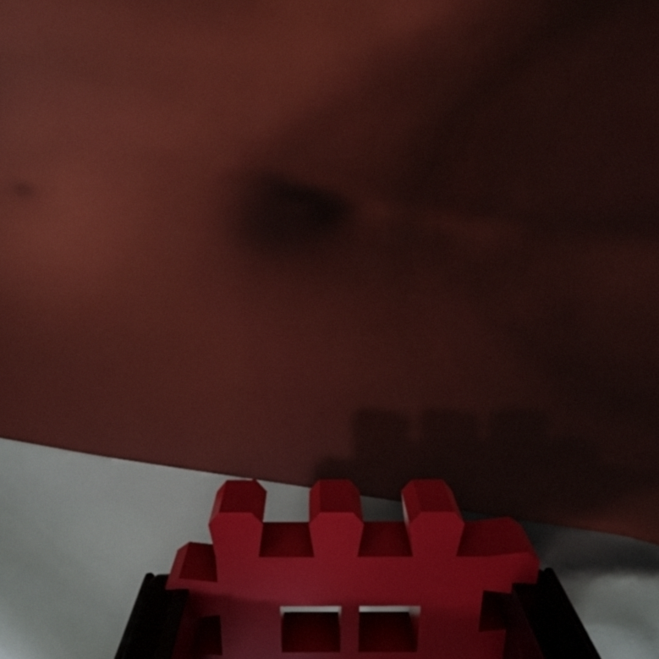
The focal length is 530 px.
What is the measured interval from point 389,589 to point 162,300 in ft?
0.186

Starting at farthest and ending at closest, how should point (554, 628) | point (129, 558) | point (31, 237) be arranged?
point (129, 558) > point (31, 237) > point (554, 628)

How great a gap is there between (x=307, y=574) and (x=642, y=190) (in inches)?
3.04

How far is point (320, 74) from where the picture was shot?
78mm

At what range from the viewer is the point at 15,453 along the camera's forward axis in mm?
101

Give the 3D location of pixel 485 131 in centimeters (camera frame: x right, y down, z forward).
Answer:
(2.4, -3.1, 8.2)

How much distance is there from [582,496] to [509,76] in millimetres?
79

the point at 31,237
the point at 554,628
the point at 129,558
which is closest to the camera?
the point at 554,628

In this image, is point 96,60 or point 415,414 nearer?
point 96,60

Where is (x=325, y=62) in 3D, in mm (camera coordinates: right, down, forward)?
(-1, -40, 77)

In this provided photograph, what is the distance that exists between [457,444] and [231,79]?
7.5 centimetres

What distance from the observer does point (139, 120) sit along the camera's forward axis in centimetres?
8.0

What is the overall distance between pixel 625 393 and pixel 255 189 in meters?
0.075

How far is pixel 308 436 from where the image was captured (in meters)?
0.101

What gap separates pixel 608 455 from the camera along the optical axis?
0.339 feet

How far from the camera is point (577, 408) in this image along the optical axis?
100 mm

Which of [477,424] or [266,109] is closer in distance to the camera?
[266,109]

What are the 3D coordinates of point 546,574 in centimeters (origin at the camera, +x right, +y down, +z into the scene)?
(2.9, 3.2, 7.3)

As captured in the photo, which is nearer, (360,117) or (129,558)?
(360,117)

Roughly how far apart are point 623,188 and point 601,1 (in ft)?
0.092

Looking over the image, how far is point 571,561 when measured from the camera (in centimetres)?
11.2

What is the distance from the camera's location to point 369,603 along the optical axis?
0.072m

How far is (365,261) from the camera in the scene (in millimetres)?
89
